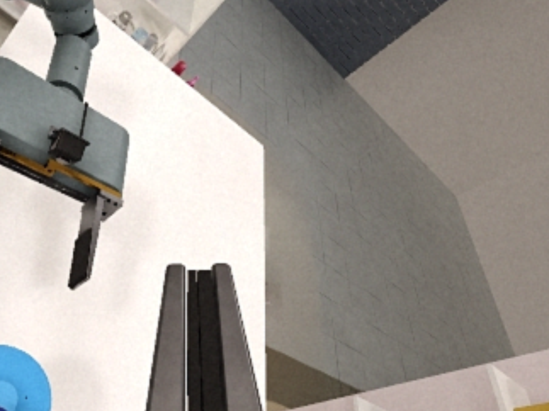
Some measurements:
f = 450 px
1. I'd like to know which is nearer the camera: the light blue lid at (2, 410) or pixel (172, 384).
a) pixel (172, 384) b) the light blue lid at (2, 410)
a
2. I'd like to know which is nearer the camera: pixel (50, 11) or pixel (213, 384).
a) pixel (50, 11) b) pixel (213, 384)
b
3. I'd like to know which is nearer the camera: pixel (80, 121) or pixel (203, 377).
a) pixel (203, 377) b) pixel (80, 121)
a
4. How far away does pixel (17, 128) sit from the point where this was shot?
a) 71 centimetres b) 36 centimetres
b
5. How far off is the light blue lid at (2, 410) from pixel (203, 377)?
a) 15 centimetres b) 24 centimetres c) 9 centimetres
b
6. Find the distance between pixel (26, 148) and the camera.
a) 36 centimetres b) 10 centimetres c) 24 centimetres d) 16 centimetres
a
